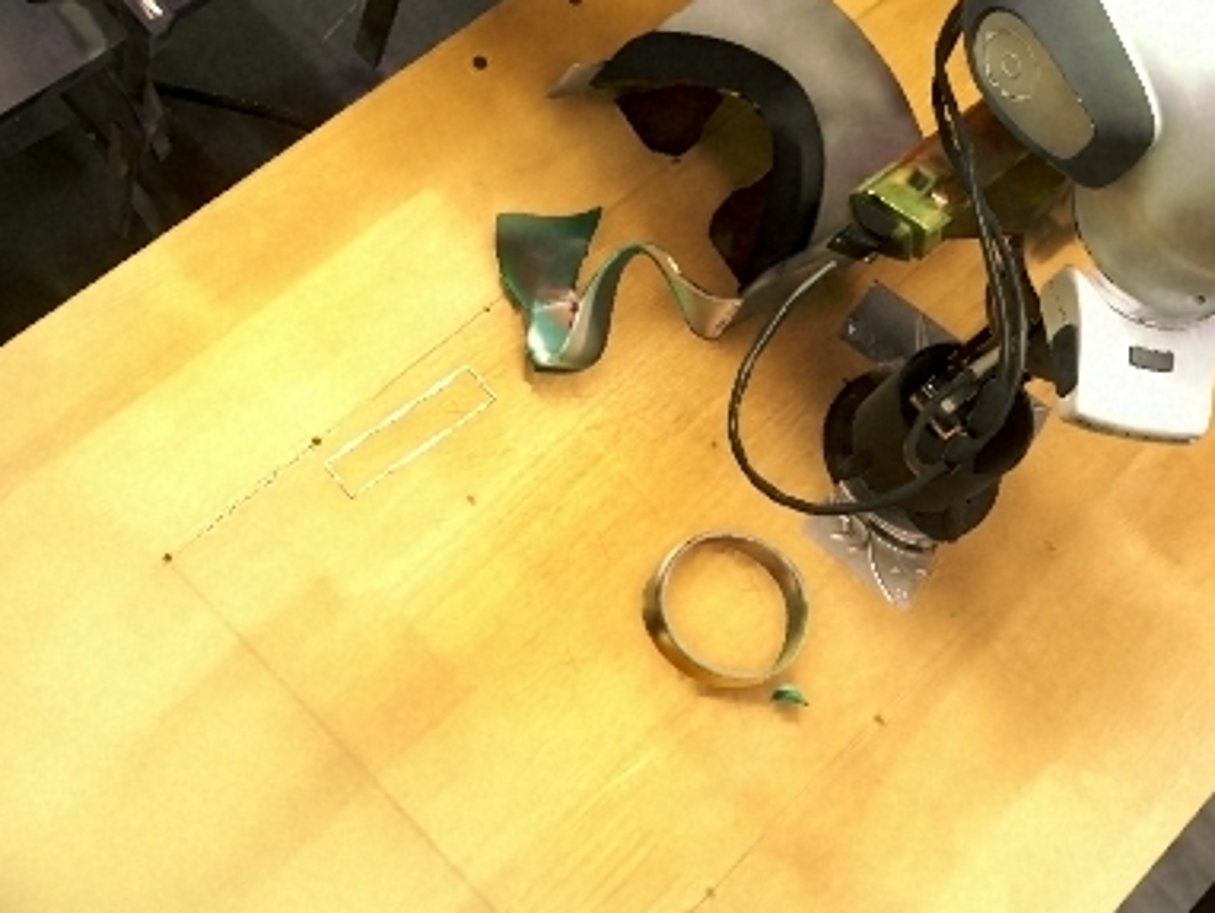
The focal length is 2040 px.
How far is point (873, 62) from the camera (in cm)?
115.1
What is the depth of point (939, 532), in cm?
112.2
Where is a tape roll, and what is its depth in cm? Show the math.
Location: (659, 580)
Opposite edges: (643, 609), (807, 609)
Apparent span = 807 - 643 = 164 px
Physical span: about 8.7 cm
Depth = focal length * physical span / apparent span = 2040 * 8.7 / 164 = 108.2 cm
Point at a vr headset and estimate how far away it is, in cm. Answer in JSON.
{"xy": [729, 23], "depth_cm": 116.8}
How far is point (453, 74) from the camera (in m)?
1.195
